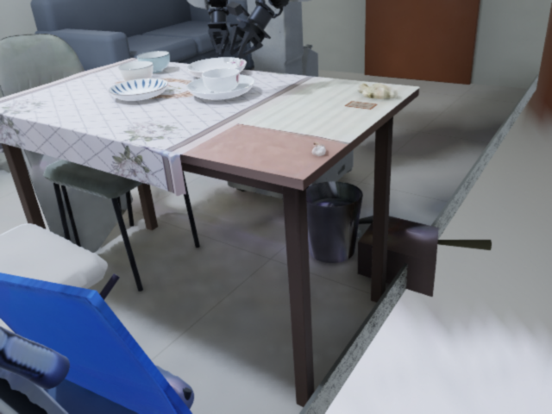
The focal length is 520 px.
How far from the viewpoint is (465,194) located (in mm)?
2460

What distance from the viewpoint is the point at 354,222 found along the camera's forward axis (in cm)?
200.9

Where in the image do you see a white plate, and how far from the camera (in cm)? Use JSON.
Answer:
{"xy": [157, 87], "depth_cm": 170.1}

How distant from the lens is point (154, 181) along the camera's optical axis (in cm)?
130.4

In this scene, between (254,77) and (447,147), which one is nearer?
(254,77)

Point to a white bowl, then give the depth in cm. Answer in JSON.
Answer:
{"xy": [226, 79], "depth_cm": 155.3}

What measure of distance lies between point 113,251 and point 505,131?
2.29 metres

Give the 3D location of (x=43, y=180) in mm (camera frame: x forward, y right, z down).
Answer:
(2093, -927, -105)

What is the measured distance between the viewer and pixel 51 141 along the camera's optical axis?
1501 mm

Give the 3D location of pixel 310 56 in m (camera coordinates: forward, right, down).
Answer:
(2.515, 0.163, -0.721)

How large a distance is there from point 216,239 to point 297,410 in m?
0.98

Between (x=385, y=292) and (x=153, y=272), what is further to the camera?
(x=153, y=272)

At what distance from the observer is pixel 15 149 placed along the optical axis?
1.75m

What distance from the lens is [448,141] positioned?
3101 mm

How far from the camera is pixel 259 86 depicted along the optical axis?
1675 mm

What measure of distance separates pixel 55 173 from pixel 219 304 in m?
0.77

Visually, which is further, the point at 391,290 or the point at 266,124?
the point at 391,290

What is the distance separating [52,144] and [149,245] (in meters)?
0.86

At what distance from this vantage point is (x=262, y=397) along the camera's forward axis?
1518mm
